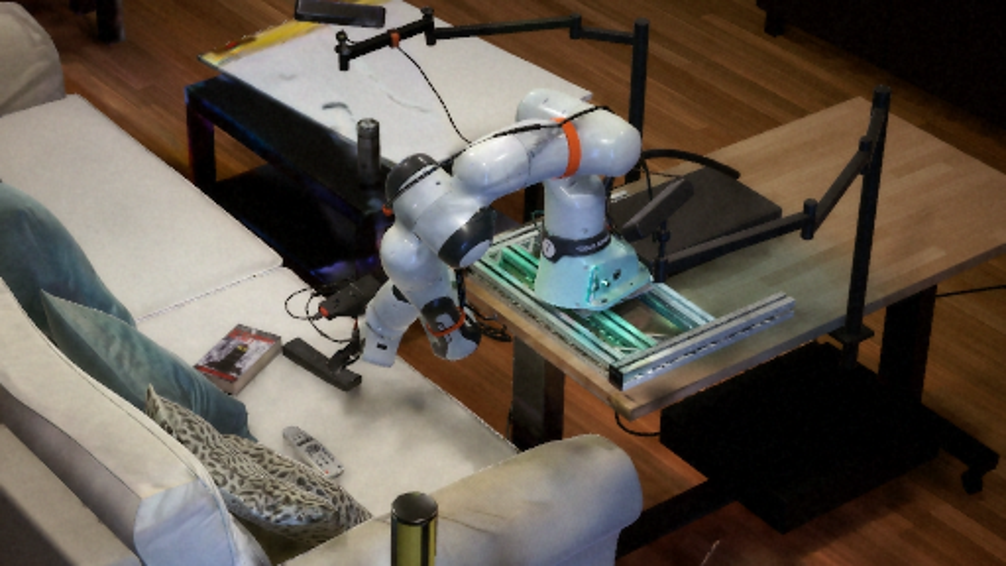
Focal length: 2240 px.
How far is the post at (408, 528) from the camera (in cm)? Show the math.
Actual size ~ 6.4 cm
Edges: (391, 528), (435, 528)
Apparent size = 435 - 391 = 44 px
Depth = focal length * actual size / apparent size = 2240 * 6.4 / 44 = 325.8 cm
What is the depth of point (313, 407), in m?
4.364
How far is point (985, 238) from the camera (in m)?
4.463
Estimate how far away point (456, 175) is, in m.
3.811
